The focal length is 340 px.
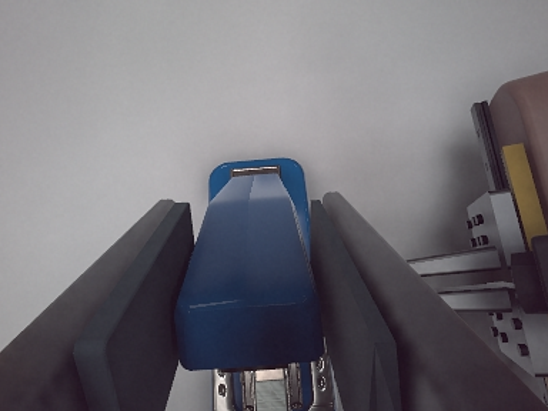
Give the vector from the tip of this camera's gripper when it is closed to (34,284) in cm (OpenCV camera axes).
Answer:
(-12.0, 3.3, 9.7)

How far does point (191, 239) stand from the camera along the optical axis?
0.072m

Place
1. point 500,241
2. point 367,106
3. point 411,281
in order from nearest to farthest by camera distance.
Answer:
point 411,281
point 500,241
point 367,106

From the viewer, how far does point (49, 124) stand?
0.191 m

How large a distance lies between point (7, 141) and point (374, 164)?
0.682 ft

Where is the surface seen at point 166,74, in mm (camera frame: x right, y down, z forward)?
(-64, -77, 199)

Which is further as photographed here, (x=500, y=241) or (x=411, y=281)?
(x=500, y=241)

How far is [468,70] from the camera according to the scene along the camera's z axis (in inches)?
7.95

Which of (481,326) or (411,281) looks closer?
(411,281)

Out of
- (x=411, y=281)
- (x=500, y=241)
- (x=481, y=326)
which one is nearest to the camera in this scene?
(x=411, y=281)

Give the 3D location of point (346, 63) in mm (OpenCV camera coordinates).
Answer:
(42, -84, 202)

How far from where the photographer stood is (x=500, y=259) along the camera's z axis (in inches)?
4.74

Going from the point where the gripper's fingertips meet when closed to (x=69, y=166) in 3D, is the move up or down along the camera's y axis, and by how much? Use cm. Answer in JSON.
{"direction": "up", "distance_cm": 3.1}

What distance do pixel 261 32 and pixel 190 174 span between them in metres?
0.098

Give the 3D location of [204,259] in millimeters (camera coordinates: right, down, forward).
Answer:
(-13, 10, 61)

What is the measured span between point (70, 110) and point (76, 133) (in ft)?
0.050

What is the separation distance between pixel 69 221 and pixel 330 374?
6.04 inches

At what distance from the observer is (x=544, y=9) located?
0.212 meters

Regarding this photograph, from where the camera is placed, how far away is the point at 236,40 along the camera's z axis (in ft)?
0.670

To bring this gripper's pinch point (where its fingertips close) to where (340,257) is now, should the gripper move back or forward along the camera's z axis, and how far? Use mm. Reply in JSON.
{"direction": "back", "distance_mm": 27}

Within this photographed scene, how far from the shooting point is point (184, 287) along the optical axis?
54mm

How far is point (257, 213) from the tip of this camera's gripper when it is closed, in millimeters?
7

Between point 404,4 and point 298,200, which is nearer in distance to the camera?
point 298,200

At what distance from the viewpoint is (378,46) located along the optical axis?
0.672ft

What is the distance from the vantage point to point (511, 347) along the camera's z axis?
12.6 centimetres

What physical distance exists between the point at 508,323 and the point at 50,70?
0.260m

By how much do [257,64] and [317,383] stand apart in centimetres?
17.2
